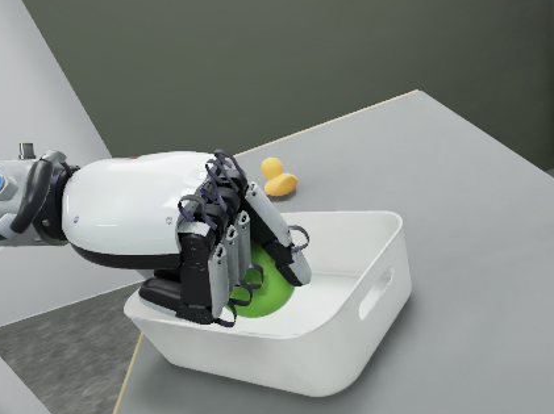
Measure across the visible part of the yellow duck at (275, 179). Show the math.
True size ≈ 7.3 cm
Opposite edges: (262, 165), (288, 193)
Size in pixels = sqrt((288 - 262)^2 + (193 - 165)^2) = 38 px
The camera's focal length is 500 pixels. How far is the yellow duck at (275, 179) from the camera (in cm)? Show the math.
Distance from the camera = focal length * true size / size in pixels = 500 * 7.3 / 38 = 96.1 cm
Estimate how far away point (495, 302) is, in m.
0.518
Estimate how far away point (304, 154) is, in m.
1.122
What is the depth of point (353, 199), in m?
0.841
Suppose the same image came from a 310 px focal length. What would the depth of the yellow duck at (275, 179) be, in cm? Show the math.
Distance from the camera = focal length * true size / size in pixels = 310 * 7.3 / 38 = 59.6 cm
